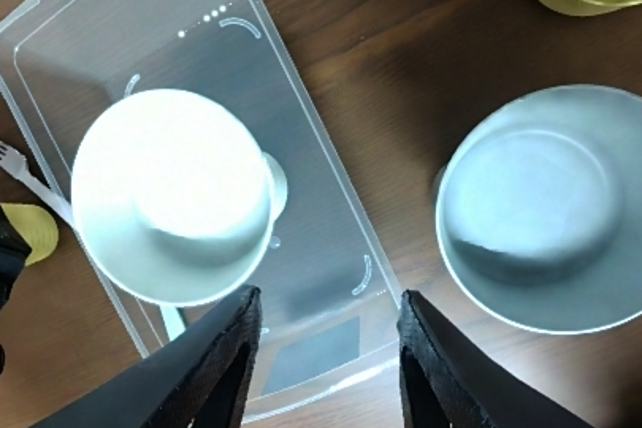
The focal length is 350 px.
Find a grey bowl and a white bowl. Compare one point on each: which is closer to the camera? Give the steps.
Grey bowl: at (622, 187), depth ≈ 19.5 cm
White bowl: at (191, 167), depth ≈ 23.4 cm
Compare the depths: 19.5 < 23.4
Answer: grey bowl
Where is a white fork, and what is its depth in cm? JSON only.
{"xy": [8, 160], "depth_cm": 35.4}
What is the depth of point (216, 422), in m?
0.077
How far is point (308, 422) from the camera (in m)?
0.347
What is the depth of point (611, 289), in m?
0.183
